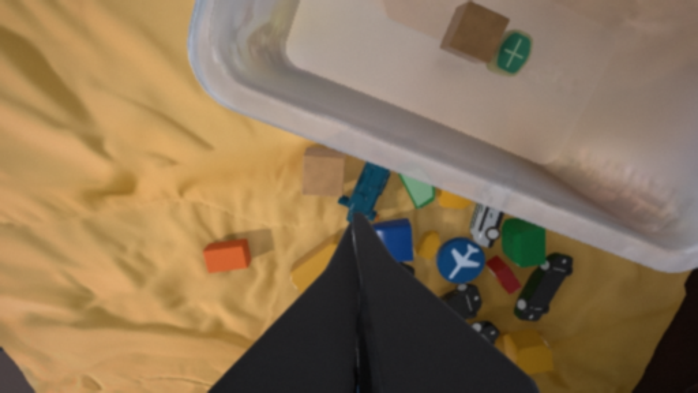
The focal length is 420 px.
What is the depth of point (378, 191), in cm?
31.4
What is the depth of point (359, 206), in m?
0.32
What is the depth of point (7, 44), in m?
0.30
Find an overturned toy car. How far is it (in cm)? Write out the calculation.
Position in the image: (539, 292)
Endpoints: (522, 320), (563, 253)
Size in pixels = √((563 - 522)² + (320 - 253)²) = 79 px
True size ≈ 6.7 cm
Distance from the camera = focal length × true size / size in pixels = 420 × 6.7 / 79 = 35.6 cm
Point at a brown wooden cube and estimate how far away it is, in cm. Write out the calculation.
Position in the image: (321, 164)
Endpoints: (322, 196), (324, 148)
Size in pixels = √((324 - 322)² + (196 - 148)²) = 48 px
True size ≈ 3.7 cm
Distance from the camera = focal length × true size / size in pixels = 420 × 3.7 / 48 = 32.4 cm
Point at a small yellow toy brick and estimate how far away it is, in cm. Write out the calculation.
Position in the image: (428, 242)
Endpoints: (421, 256), (436, 231)
Size in pixels = √((436 - 421)² + (256 - 231)²) = 29 px
True size ≈ 2.4 cm
Distance from the camera = focal length × true size / size in pixels = 420 × 2.4 / 29 = 34.8 cm
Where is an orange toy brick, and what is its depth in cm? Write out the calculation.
Position in the image: (240, 249)
Endpoints: (204, 259), (250, 252)
Size in pixels = √((250 - 204)² + (259 - 252)²) = 47 px
True size ≈ 3.6 cm
Distance from the camera = focal length × true size / size in pixels = 420 × 3.6 / 47 = 32.2 cm
